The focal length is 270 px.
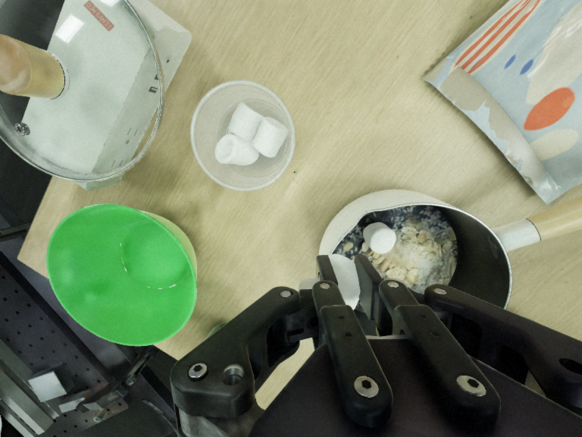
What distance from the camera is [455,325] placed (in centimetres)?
11.8

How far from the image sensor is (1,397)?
383mm

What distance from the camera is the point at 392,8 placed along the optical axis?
0.248m

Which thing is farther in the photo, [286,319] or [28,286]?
[28,286]

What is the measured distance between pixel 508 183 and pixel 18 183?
1633mm

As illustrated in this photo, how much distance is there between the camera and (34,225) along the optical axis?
339 mm

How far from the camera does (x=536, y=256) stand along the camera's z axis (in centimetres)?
29.9

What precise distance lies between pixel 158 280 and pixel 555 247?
46.5cm

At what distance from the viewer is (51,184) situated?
12.68 inches

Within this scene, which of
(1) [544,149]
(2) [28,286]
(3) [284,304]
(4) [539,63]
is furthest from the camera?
(2) [28,286]

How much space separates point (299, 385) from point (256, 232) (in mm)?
250

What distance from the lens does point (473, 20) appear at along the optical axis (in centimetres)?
24.6

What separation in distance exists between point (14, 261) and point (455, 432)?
53.9cm

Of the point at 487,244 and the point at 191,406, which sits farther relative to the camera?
the point at 487,244

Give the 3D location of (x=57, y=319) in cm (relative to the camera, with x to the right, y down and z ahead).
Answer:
(-34.6, 14.9, 39.7)

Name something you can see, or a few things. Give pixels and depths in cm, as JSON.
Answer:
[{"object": "white marshmallow", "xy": [236, 149], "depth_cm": 25.6}, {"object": "green bowl", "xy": [110, 290], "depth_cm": 31.9}]

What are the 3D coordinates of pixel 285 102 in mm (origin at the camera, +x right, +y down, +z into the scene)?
(-6, -121, 277)

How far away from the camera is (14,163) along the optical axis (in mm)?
1113
